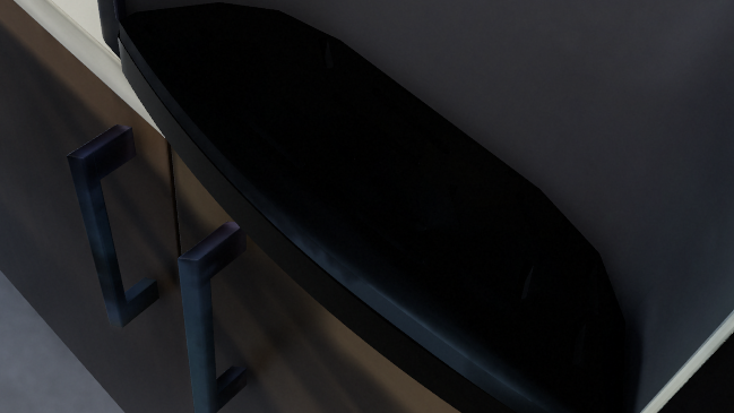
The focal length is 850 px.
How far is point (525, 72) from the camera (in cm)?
34.6
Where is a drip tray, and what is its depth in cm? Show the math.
Pixel: (241, 92)
Endpoints: (139, 11), (623, 373)
Size in the image = sqrt((623 - 139)^2 + (373 - 11)^2) = 604 px
True size: about 27.2 cm
Depth = focal length * true size / size in the image = 850 * 27.2 / 604 = 38.3 cm
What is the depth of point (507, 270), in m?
0.342
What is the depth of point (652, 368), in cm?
29.4
